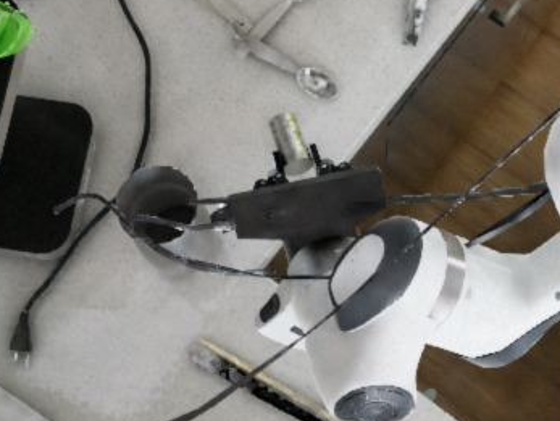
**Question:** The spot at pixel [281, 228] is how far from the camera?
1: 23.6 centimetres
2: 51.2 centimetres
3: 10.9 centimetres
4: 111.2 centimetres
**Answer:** 4

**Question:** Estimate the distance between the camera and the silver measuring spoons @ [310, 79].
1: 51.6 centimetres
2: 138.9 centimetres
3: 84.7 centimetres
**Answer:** 2

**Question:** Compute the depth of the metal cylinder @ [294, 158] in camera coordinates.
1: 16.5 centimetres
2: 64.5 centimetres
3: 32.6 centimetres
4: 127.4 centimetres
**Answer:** 4

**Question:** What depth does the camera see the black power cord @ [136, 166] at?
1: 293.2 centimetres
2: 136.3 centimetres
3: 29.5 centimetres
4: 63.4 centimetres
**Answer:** 2

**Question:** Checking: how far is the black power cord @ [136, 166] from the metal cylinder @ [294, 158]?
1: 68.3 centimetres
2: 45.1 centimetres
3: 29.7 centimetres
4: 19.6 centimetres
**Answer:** 4

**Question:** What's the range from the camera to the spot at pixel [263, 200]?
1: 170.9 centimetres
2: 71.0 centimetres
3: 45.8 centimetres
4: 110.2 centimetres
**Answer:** 4

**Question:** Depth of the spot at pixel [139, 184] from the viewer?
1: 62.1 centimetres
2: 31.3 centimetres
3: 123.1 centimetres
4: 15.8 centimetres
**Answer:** 3

